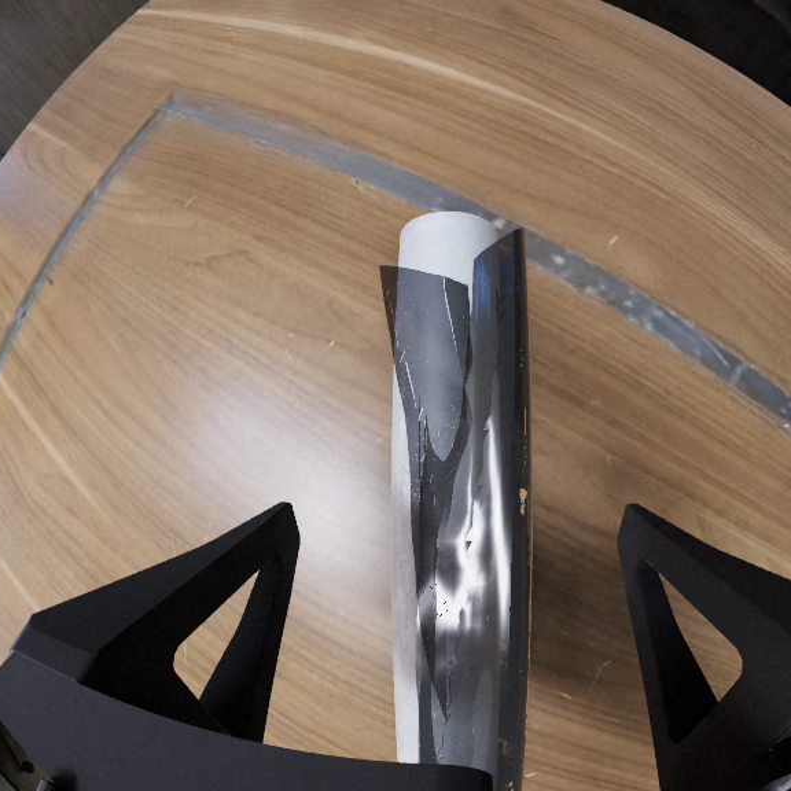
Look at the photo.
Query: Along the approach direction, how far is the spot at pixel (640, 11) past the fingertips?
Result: ~11.5 inches.
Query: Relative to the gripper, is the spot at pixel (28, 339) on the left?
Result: Yes.
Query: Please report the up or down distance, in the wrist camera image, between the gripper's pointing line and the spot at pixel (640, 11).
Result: 10.0 inches up.
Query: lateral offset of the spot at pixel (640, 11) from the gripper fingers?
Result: 6.0 inches right.
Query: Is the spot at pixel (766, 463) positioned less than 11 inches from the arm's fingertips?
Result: Yes.
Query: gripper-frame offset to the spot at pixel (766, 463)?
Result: 6.6 inches right, 1.7 inches down, 3.3 inches forward.
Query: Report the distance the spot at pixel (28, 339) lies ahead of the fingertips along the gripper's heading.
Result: ~4.8 inches.
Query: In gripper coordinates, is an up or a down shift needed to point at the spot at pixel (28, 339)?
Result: Up.
